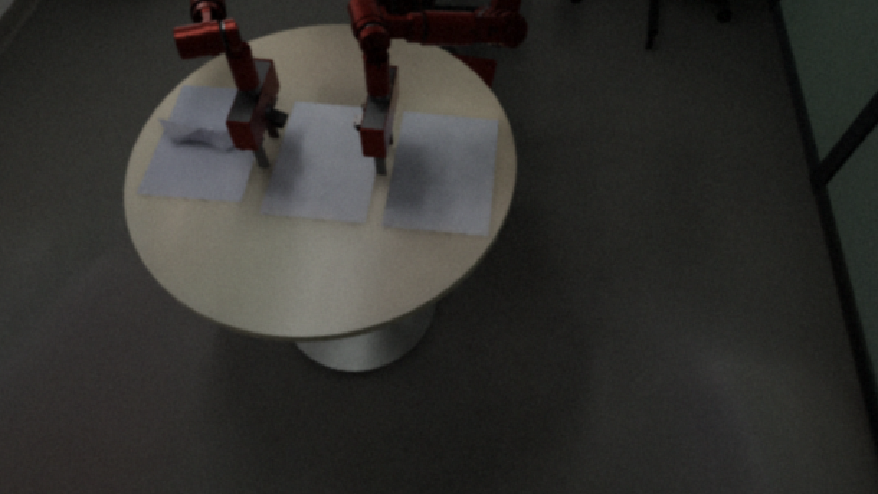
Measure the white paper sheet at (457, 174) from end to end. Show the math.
True size ≈ 20.4 cm
Edge pixels: (393, 168), (493, 178)
Size in the image = sqrt((493 - 393)^2 + (178 - 168)^2) = 100 px
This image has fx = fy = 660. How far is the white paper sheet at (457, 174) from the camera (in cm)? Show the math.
Distance from the camera = focal length * true size / size in the image = 660 * 20.4 / 100 = 134.6 cm
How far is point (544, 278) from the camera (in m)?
1.970
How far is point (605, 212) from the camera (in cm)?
211.0
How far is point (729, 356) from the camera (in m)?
1.848
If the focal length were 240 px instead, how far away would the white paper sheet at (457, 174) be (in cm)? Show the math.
Distance from the camera = focal length * true size / size in the image = 240 * 20.4 / 100 = 49.0 cm
